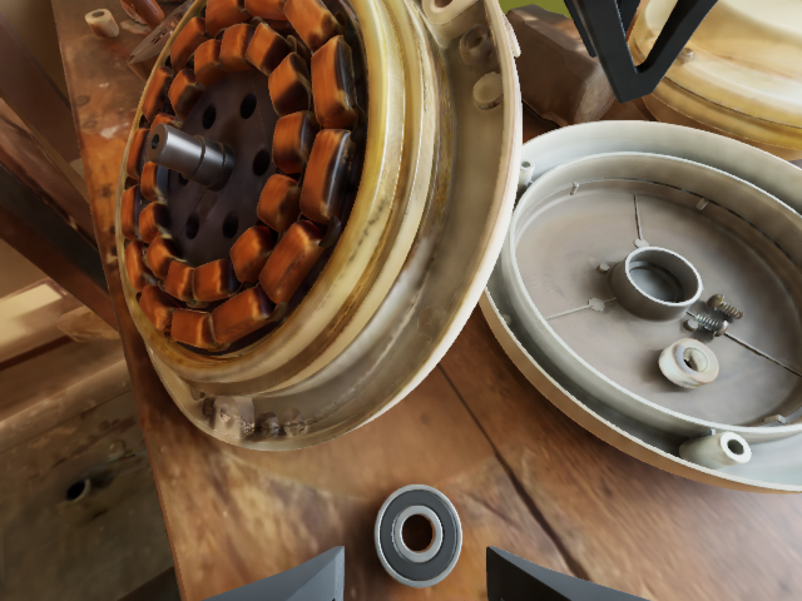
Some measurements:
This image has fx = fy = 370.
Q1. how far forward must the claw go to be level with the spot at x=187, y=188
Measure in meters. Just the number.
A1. 0.015

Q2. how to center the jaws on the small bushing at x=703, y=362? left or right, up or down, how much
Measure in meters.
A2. 0.131 right / 0.059 up

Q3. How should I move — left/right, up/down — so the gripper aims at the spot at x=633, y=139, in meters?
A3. 0.137 right / 0.189 up

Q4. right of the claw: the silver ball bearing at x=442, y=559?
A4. Yes

